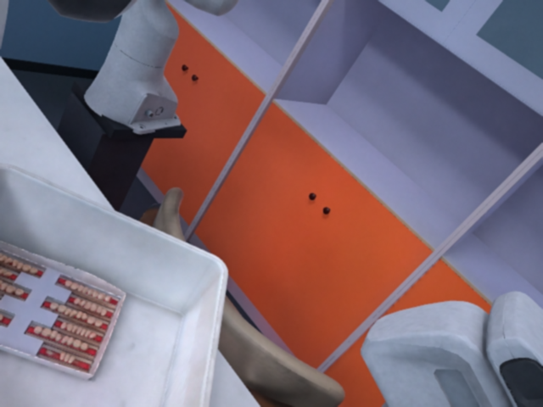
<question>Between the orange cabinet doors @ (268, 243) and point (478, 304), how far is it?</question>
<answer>0.76 metres</answer>
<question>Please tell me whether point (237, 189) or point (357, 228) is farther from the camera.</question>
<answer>Point (237, 189)</answer>
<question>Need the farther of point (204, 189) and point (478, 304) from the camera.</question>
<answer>Point (204, 189)</answer>
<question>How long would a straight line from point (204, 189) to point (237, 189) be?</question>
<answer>0.19 metres</answer>
